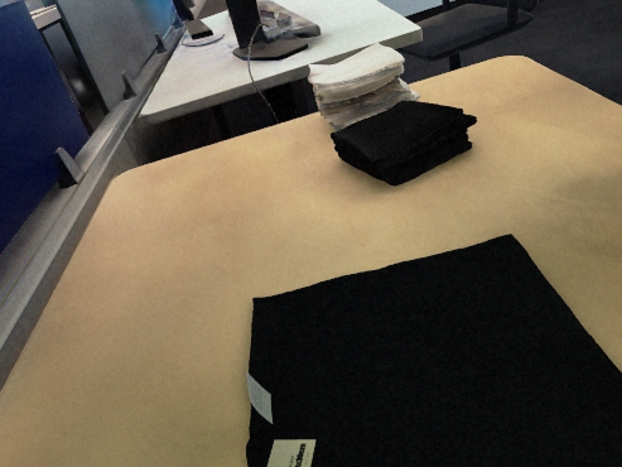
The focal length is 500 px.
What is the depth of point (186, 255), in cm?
77.2
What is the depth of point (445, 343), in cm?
47.9
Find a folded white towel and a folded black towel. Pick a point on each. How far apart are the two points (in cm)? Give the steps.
Folded white towel: pixel (377, 58), depth ≈ 94.6 cm
Folded black towel: pixel (386, 171), depth ≈ 74.9 cm
Offset across the image ≈ 24.8 cm
Depth offset = 94.6 − 74.9 = 19.7 cm
Total distance = √(offset across the image² + depth offset²) = √(24.8² + 19.7²) = 31.7 cm
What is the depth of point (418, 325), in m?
0.509
